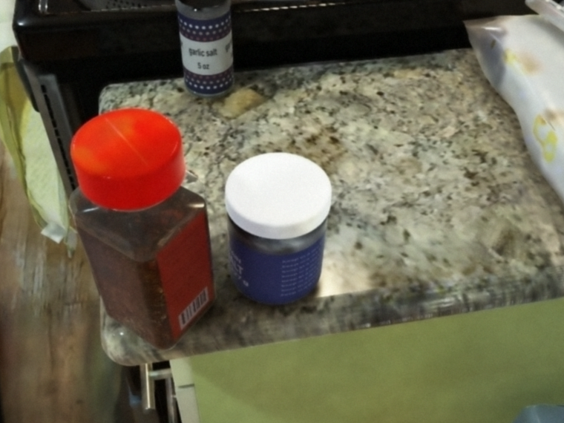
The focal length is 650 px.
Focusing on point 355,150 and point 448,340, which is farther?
point 448,340

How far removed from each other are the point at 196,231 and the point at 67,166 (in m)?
0.36

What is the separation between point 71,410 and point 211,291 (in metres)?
1.00

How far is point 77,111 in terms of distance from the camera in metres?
0.63

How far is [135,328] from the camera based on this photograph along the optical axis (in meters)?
0.41

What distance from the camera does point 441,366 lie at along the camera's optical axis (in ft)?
2.08

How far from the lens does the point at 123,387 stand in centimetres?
131.9

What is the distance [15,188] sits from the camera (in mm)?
1703

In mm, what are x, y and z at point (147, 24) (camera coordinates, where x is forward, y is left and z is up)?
(571, 117, 162)

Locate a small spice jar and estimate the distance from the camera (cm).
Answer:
[205, 63], 56.2 cm

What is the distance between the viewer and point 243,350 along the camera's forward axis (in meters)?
0.54

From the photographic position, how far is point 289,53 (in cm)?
62.5

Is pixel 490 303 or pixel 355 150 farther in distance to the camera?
pixel 355 150

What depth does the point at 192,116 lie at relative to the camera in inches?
22.61

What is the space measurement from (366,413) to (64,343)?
0.90 meters

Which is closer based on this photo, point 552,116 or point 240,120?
point 552,116

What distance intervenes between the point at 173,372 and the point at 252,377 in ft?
0.24

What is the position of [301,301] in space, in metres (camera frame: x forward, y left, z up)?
(0.440, -0.013, -0.062)
